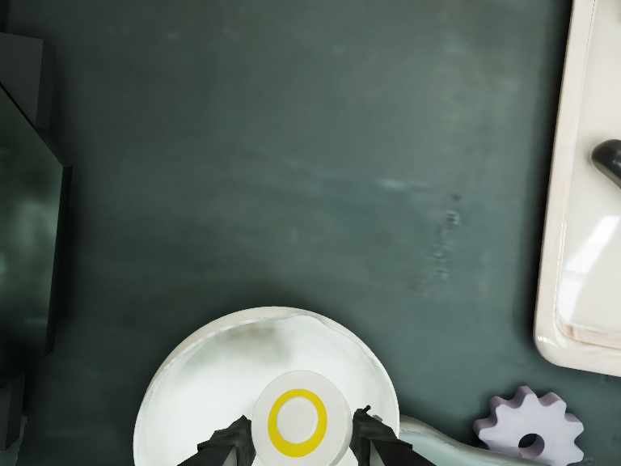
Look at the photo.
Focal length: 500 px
Camera distance of the purple toy gear at pixel [528, 418]? Measure in cm. Tell me briefly.
Estimated at 24.8 centimetres.
So how far away from us is the point at [25, 180] in this picture? Measure in cm. Tell me briefly.
Estimated at 21.2 centimetres.
Which is farther out, the point at [411, 455] or the point at [226, 65]? Answer in a sentence.
It's the point at [226, 65].
Estimate, in the real 3D scene, the distance from the purple toy gear at pixel [528, 418] to the point at [519, 294]. Measure in cm. Tell me briefly.
6.1 centimetres
Checking: how far is the point at [202, 4] from my camera right now? Measure in cm. Answer in a sentence.
The point at [202, 4] sits about 23.1 centimetres away.
So how far away from us is the point at [204, 407] in this picture? Measure in cm. Tell me briefly.
24.2 centimetres or so.
